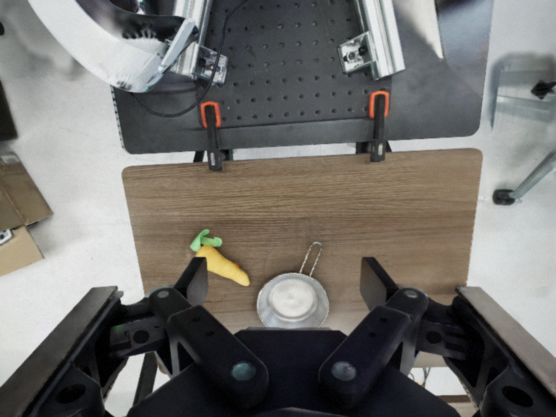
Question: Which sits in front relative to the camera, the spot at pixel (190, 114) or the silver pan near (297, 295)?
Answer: the spot at pixel (190, 114)

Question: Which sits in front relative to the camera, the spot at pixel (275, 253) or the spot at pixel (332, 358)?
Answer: the spot at pixel (332, 358)

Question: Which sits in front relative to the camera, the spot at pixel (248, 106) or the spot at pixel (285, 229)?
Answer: the spot at pixel (248, 106)

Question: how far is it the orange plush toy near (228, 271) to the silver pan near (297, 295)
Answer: 0.146m

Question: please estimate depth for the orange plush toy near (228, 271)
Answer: 0.544m

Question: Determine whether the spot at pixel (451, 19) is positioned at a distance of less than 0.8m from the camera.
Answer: yes

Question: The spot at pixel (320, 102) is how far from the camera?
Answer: 0.475m

